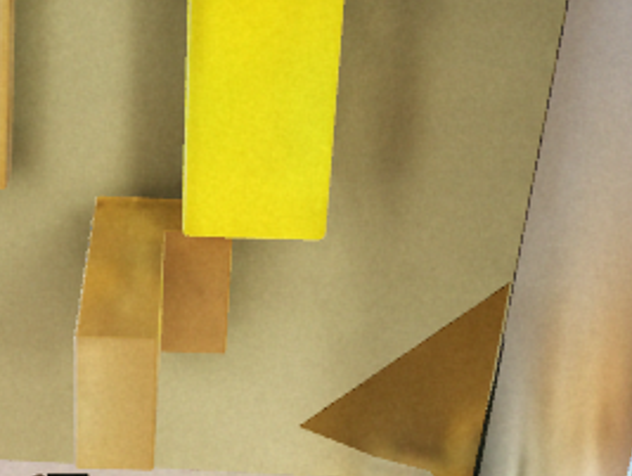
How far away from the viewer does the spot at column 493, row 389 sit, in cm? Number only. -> 35.2
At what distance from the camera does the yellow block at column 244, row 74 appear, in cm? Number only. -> 28.2
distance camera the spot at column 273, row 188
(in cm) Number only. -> 29.3
